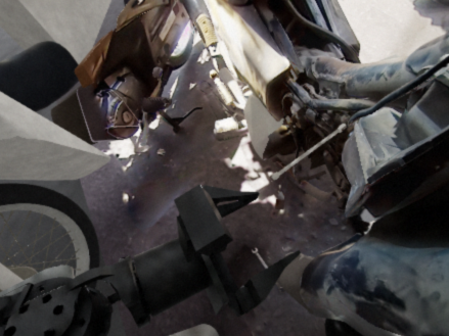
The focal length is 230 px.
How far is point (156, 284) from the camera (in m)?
0.20
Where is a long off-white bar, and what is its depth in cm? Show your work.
Pixel: (274, 176)
Edges: (272, 178), (345, 124)
Span in the image = sqrt((345 - 272)^2 + (178 - 124)^2) = 91 px
Real span: about 15.3 cm
Depth = focal length * real span / span in the image = 230 * 15.3 / 91 = 38.7 cm
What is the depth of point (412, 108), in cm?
17.7
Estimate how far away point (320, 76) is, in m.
0.40
